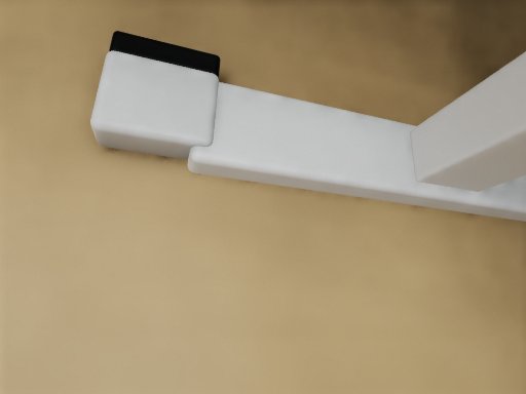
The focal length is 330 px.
I'm wondering whether the white block at (176, 118) is less wide than 200 mm. Yes or no?
Yes
Distance of the white block at (176, 118) from the lens?
226 mm
